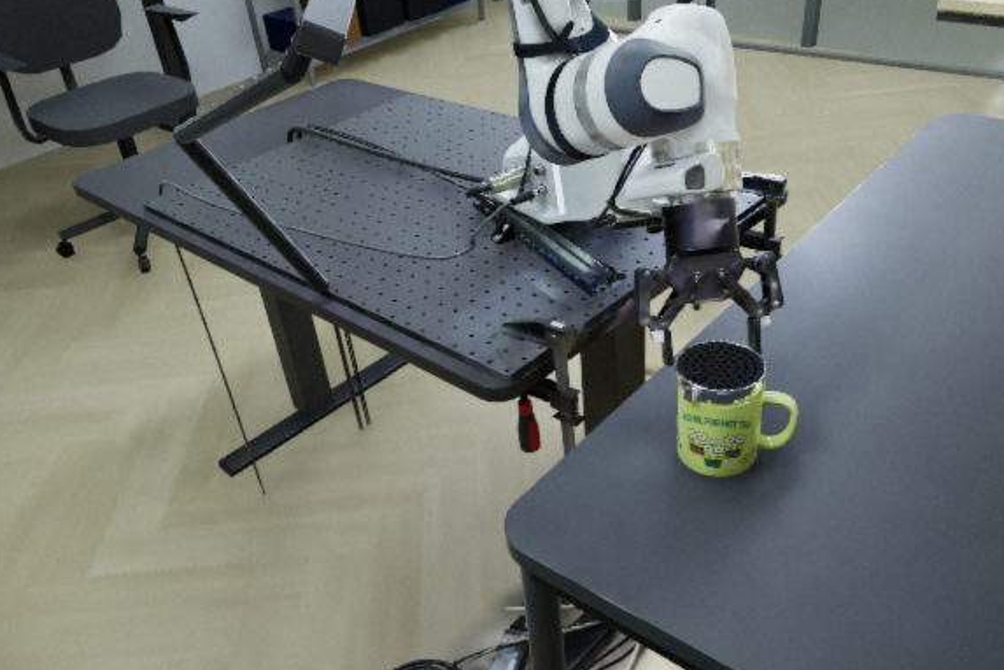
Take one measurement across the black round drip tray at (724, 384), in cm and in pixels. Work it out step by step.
Actual span ≈ 8.8 cm
Edge pixels: (676, 371), (765, 371)
Apparent span = 765 - 676 = 89 px
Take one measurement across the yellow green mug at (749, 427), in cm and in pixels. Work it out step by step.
Actual span ≈ 11.8 cm
Edge pixels: (678, 432), (795, 425)
Apparent span = sqrt((795 - 678)^2 + (432 - 425)^2) = 117 px
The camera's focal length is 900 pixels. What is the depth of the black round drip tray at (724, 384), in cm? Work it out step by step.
Depth = focal length * actual span / apparent span = 900 * 8.8 / 89 = 89.0 cm
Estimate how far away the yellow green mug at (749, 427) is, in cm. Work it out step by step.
Depth = focal length * actual span / apparent span = 900 * 11.8 / 117 = 90.8 cm
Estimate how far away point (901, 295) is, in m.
1.189
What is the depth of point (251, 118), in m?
1.944
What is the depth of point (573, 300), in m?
1.192
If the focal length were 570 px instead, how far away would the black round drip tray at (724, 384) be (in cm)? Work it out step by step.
Depth = focal length * actual span / apparent span = 570 * 8.8 / 89 = 56.4 cm
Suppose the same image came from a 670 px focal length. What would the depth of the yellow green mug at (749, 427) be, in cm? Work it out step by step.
Depth = focal length * actual span / apparent span = 670 * 11.8 / 117 = 67.6 cm
